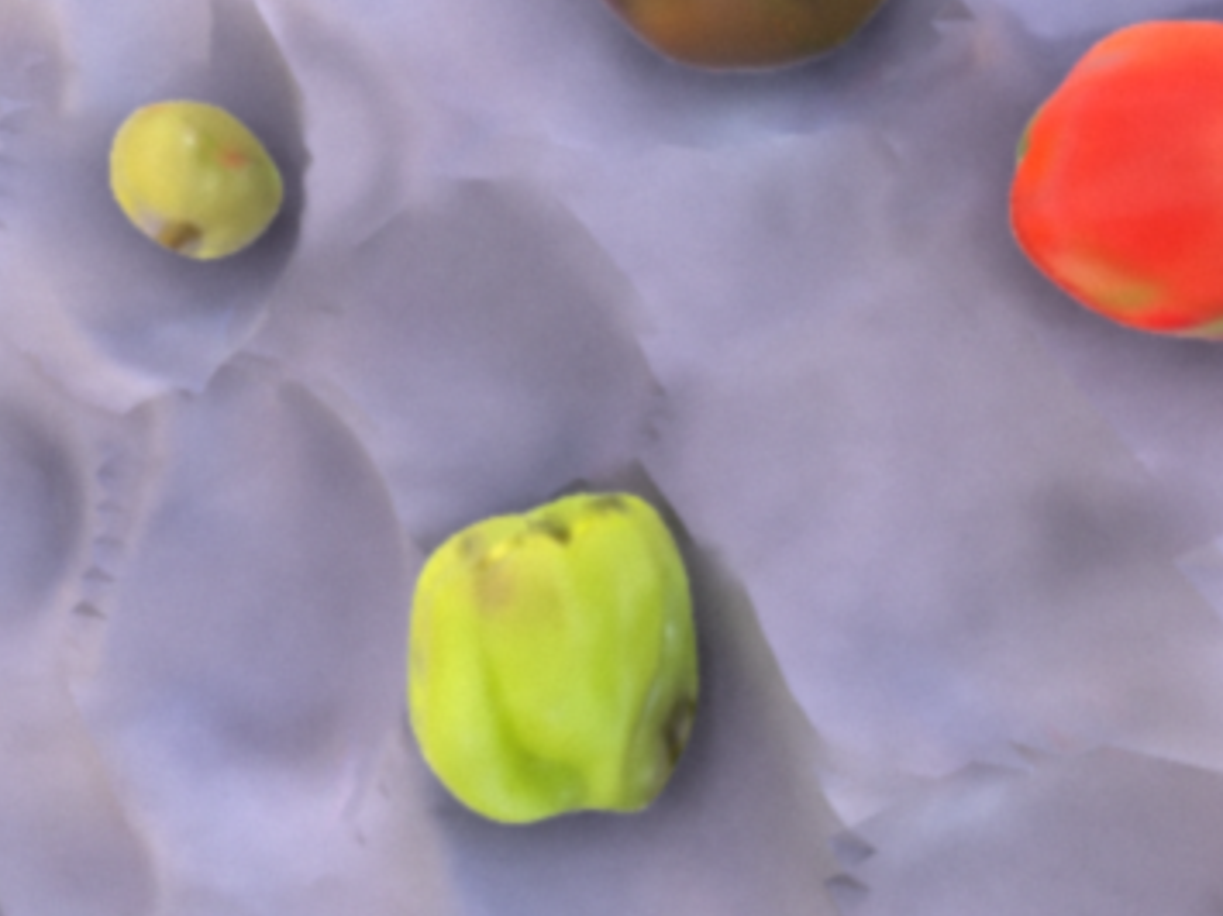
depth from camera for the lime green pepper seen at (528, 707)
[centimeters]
17.5 cm

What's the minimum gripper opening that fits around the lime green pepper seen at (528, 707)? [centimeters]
4.5 cm

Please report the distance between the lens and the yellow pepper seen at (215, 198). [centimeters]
22.9 cm

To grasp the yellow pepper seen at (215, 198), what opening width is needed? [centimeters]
3.2 cm

